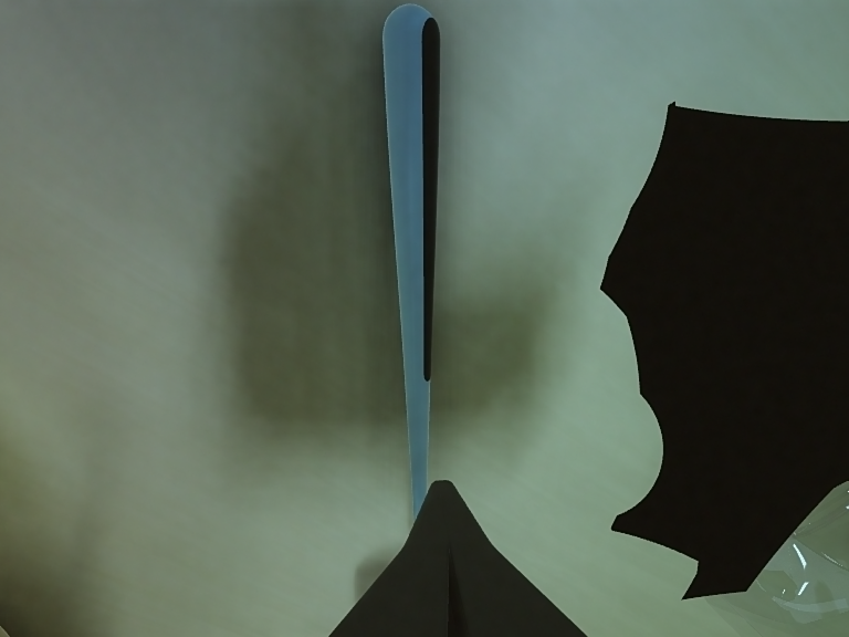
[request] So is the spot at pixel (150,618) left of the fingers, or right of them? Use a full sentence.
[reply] The lateral correction needed for the spot at pixel (150,618) is to the left.
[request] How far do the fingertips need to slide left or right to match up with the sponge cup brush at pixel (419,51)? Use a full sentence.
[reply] The left/right displacement of the sponge cup brush relative to the tool tip is 5 millimeters left.
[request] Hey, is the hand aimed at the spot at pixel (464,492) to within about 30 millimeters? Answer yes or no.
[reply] no
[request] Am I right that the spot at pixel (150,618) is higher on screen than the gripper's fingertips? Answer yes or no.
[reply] No.
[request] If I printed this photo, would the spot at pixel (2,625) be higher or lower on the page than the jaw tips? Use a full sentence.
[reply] The spot at pixel (2,625) is lower in the photo.
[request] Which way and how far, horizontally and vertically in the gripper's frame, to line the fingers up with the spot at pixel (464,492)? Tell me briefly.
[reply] The gripper should go 11 millimeters right and 42 millimeters down.
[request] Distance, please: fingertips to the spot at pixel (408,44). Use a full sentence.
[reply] The spot at pixel (408,44) lies roughly 107 millimeters from the fingertips.
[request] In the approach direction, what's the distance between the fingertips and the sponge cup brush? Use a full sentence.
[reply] For the fingertips to be even with the sponge cup brush, the arm must advance 32 millimeters.
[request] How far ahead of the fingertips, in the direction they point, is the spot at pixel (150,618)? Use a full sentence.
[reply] Along the tool axis, the spot at pixel (150,618) sits beyond the tool tip by 33 millimeters.
